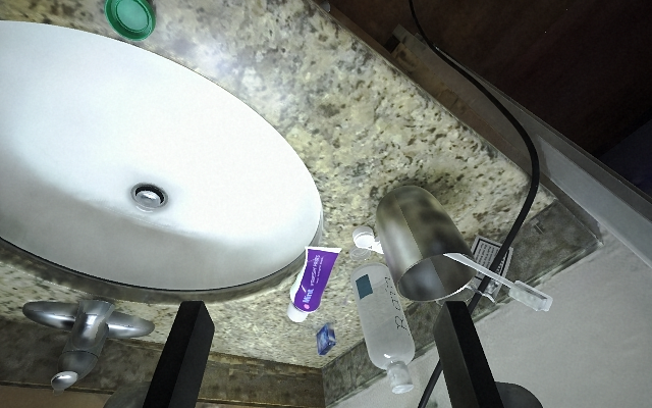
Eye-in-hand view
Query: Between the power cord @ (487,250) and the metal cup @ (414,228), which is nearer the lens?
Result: The metal cup.
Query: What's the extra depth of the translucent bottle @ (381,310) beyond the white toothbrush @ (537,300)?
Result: 0.17 m.
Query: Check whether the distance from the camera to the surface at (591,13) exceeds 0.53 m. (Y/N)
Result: Y.
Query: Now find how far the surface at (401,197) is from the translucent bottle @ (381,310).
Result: 0.15 m.
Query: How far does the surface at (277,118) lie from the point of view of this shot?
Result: 0.30 m.
